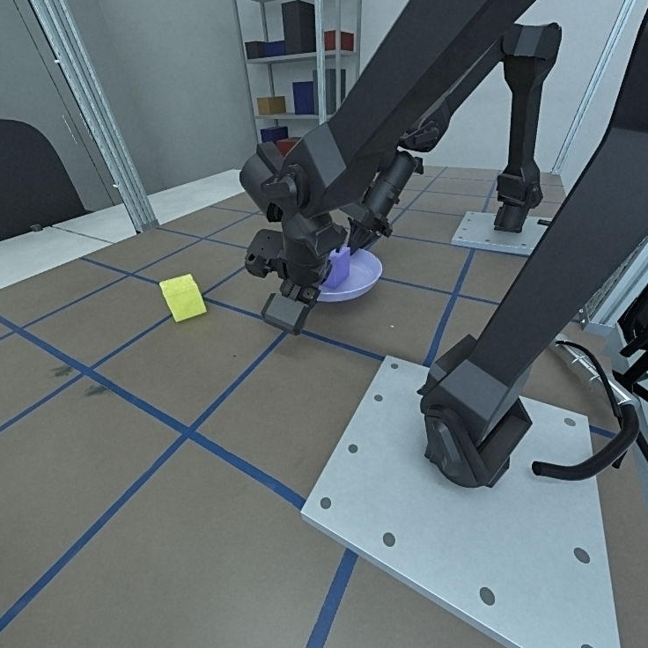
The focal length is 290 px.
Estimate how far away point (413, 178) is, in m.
1.31
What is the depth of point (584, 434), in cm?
32.3
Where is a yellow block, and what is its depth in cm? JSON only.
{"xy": [188, 299], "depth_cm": 54.5}
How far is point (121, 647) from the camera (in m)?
0.23
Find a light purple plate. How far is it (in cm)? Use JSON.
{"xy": [363, 263], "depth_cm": 60.8}
